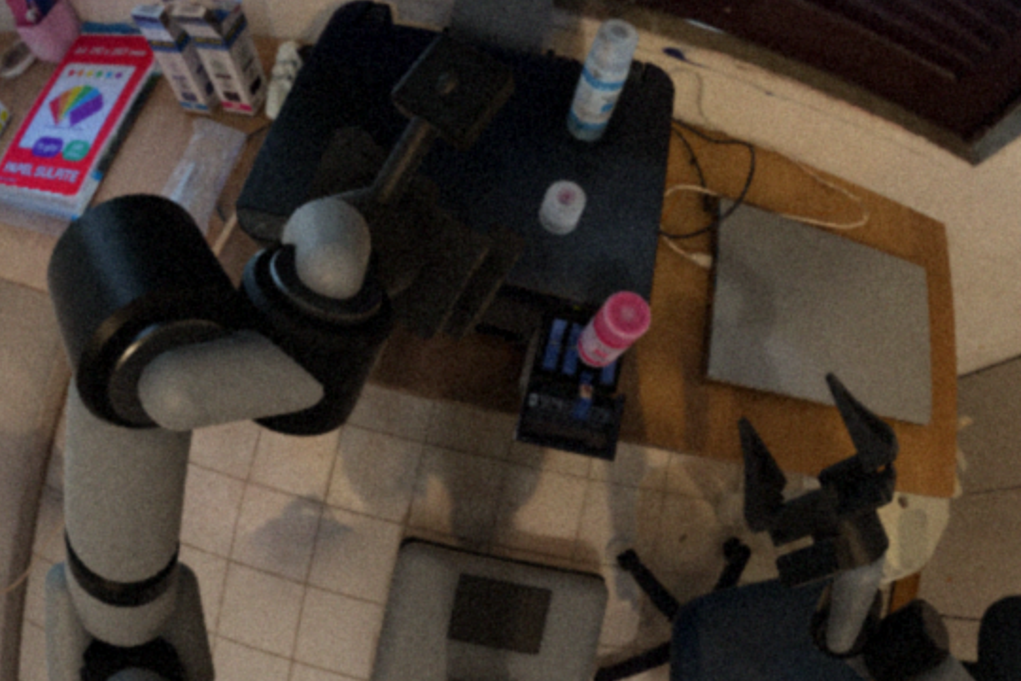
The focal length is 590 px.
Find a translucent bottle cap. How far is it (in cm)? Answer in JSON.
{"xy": [562, 212], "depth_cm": 47.3}
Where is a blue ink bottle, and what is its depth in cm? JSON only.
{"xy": [590, 112], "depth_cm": 49.2}
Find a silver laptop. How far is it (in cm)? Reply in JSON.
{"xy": [832, 292], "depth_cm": 70.4}
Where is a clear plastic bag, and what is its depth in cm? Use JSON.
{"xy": [218, 157], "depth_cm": 67.7}
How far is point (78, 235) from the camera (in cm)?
15.2
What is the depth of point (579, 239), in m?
0.51
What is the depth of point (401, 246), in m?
0.27
